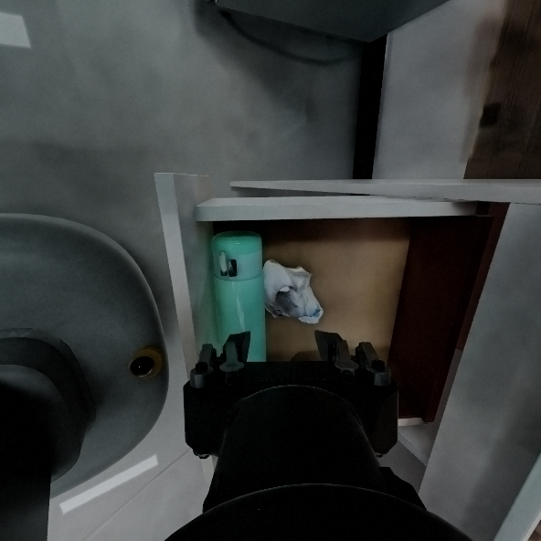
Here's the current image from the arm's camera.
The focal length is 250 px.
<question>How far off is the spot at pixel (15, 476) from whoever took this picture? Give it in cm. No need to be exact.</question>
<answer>28 cm</answer>
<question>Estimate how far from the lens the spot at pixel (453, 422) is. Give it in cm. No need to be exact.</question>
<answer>28 cm</answer>
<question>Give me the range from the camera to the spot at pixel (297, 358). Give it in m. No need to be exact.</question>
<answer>0.42 m</answer>
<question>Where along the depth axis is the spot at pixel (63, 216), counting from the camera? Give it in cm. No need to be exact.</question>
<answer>58 cm</answer>
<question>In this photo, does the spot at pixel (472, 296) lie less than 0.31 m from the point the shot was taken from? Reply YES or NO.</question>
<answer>NO</answer>
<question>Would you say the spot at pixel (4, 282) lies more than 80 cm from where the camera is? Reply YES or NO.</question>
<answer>NO</answer>
